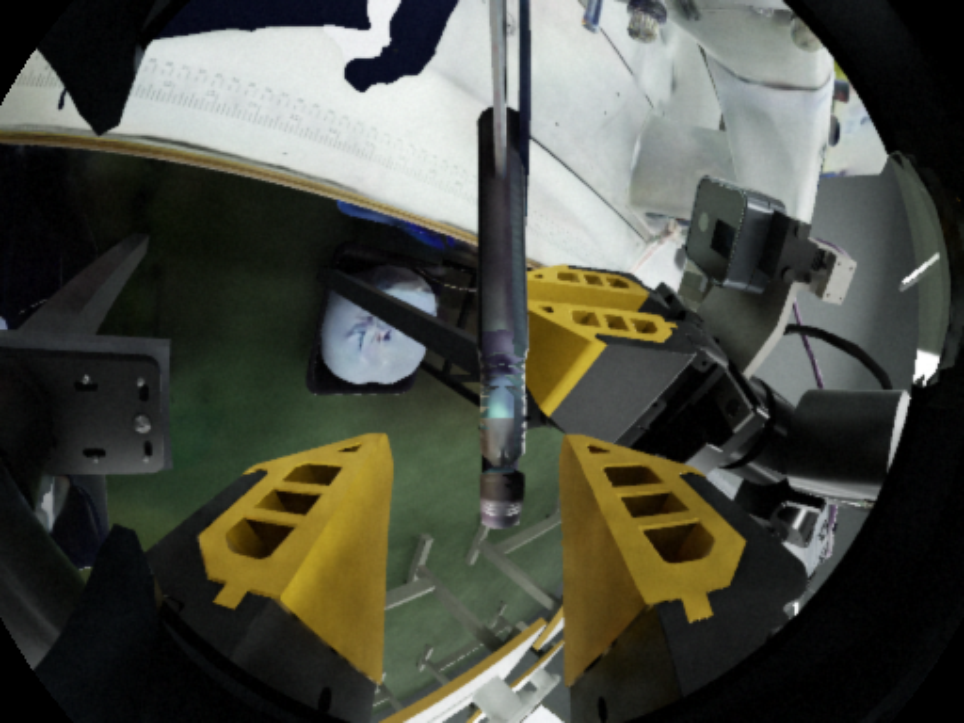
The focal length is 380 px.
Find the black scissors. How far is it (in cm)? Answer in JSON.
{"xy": [511, 345], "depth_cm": 8.6}
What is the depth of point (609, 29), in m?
0.29
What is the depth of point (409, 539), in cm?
175.1
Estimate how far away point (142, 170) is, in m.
0.52
